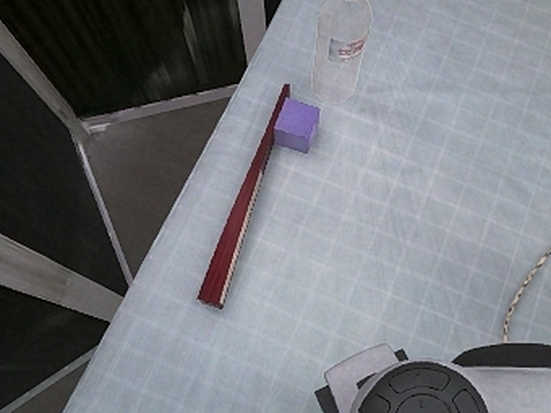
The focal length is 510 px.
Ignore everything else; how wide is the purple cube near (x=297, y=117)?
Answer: 5.6 centimeters
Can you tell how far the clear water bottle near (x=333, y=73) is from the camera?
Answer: 68.2 centimeters
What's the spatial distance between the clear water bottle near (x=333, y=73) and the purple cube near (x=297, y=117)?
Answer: 7.6 centimeters
